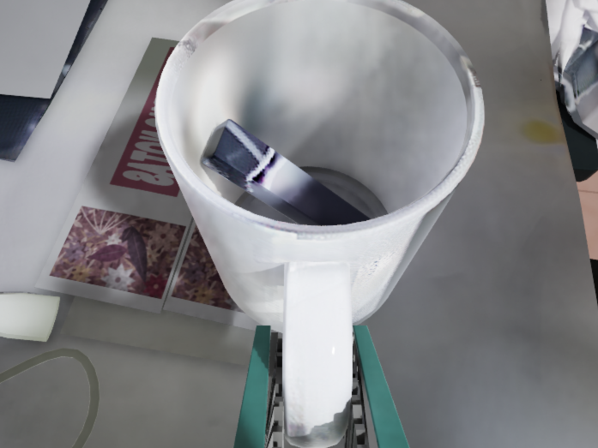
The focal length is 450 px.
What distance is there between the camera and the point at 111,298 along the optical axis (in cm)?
25.9

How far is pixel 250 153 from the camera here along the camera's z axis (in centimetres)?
15.1

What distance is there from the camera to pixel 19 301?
0.827 feet

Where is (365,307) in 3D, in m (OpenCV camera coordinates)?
(0.024, 0.030, 0.163)

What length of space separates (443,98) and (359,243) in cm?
5.9

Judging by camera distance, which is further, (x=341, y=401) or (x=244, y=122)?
(x=244, y=122)

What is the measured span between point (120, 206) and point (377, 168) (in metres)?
0.175

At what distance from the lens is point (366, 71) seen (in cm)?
15.4

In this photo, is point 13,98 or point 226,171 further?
point 13,98

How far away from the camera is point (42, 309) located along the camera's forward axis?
0.832ft

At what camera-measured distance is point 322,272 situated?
10.7cm

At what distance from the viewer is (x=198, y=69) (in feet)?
0.427

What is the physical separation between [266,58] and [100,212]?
0.182m

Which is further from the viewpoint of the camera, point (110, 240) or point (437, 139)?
point (110, 240)

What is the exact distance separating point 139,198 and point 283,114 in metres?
0.148

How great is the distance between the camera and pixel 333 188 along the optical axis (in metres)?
0.214

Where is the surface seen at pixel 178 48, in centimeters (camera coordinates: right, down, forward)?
(-3.3, -4.8, 12.0)
